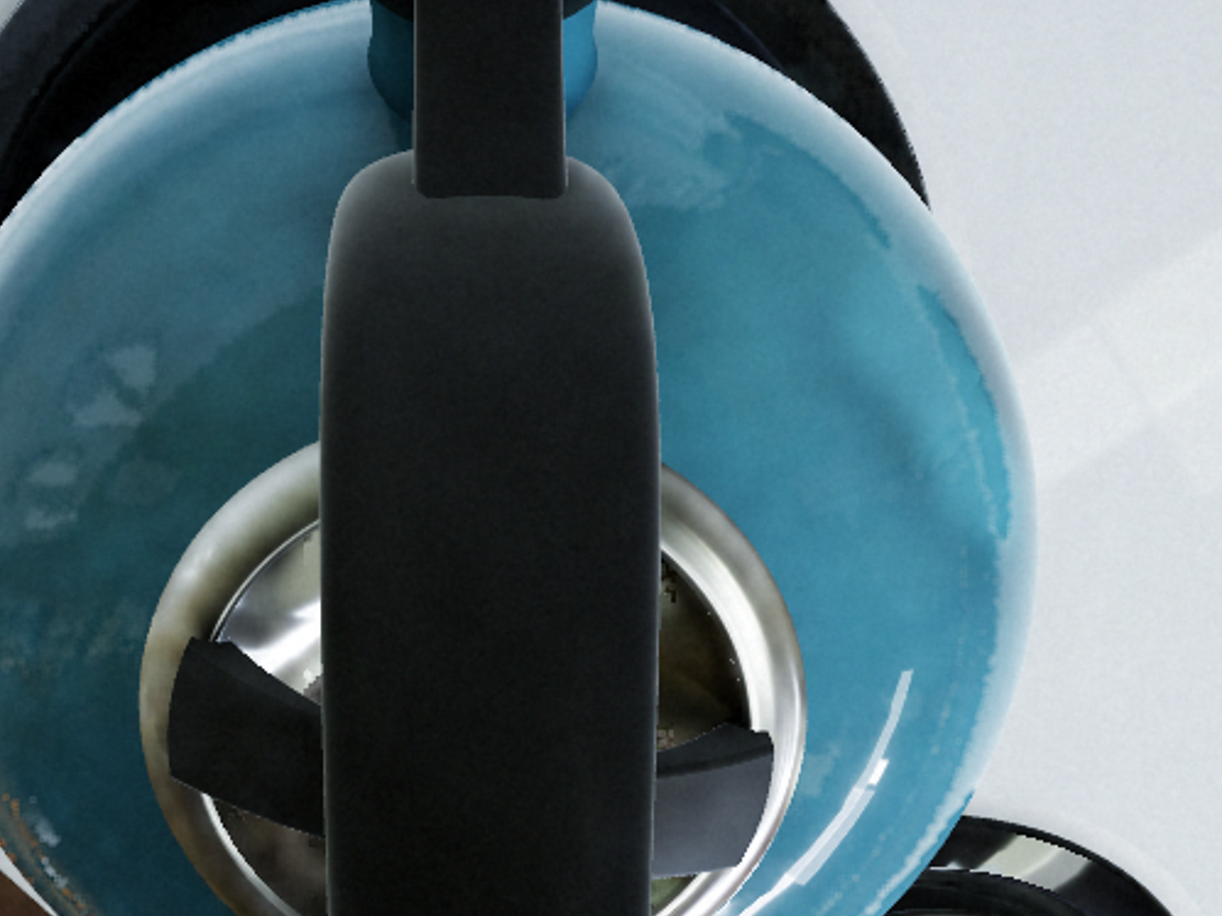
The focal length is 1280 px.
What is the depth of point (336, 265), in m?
0.12
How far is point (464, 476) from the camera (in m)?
0.10
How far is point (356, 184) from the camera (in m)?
0.13
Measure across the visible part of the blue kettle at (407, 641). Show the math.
Actual span: about 17.3 cm
Edge pixels: (32, 888), (969, 273)
Apparent span = sqrt((969 - 32)^2 + (888 - 273)^2) = 1121 px
